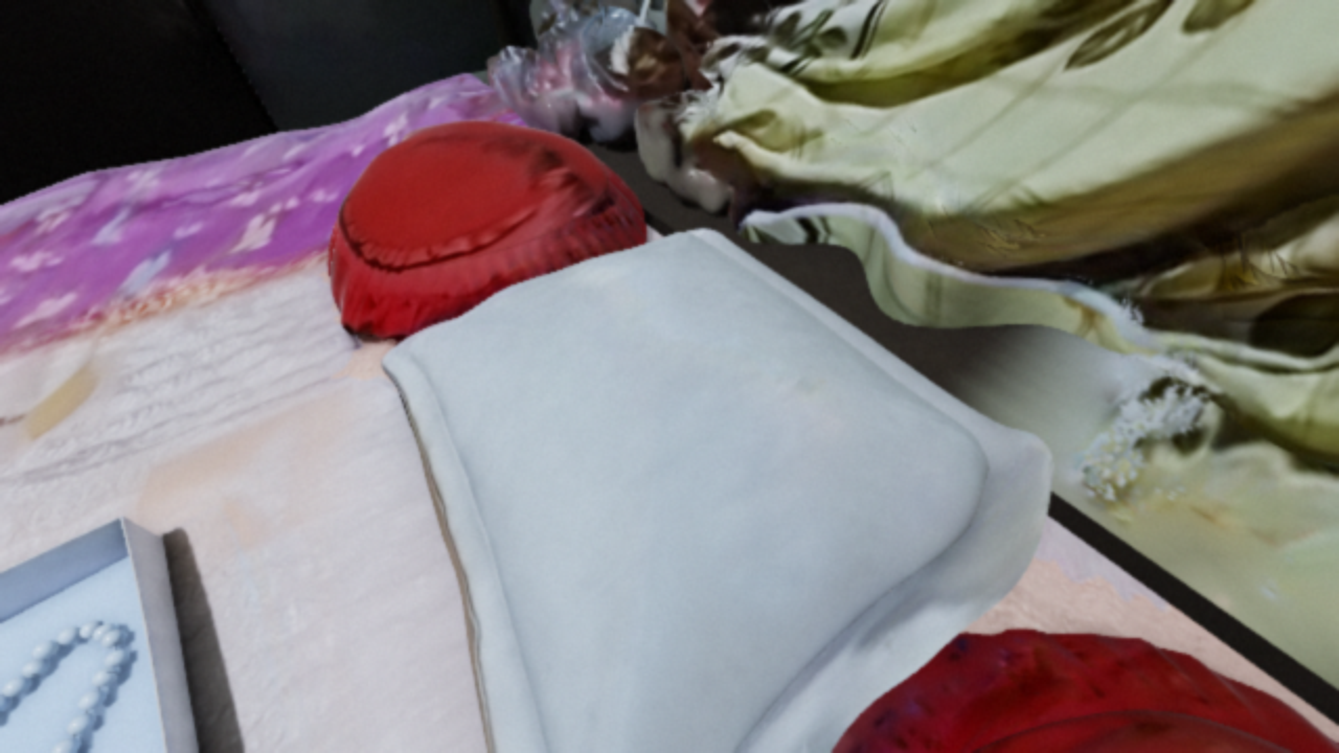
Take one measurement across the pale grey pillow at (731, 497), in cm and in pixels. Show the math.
True size ≈ 37.6 cm
Edges: (456, 574), (999, 424)
Size in pixels = √((999 - 456)² + (574 - 424)²) = 563 px
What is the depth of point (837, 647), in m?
0.24
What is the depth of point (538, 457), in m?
0.27
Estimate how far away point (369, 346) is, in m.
0.45
